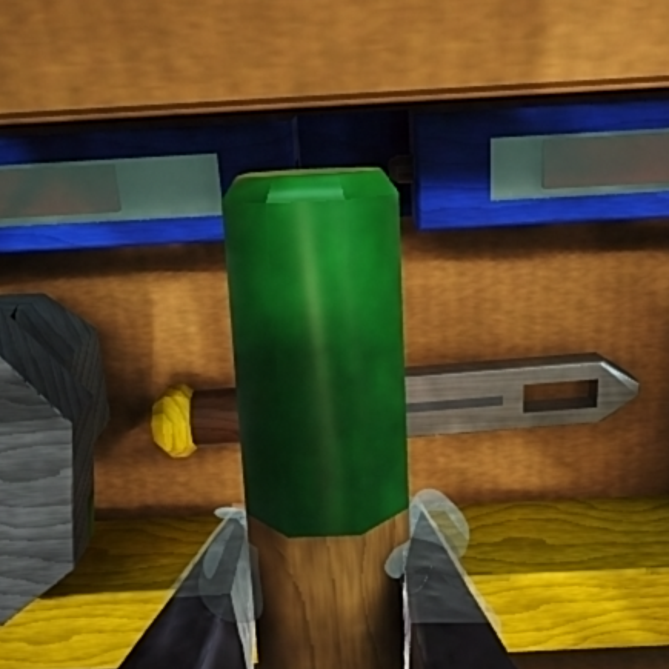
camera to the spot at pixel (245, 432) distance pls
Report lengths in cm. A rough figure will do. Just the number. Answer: 9
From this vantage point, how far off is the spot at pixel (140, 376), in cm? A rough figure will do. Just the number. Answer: 21
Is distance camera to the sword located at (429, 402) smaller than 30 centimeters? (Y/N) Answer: Y
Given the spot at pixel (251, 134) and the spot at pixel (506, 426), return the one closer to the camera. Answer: spot at pixel (251, 134)
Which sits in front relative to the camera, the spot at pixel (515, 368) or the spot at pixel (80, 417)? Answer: spot at pixel (80, 417)
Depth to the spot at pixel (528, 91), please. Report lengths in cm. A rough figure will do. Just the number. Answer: 11
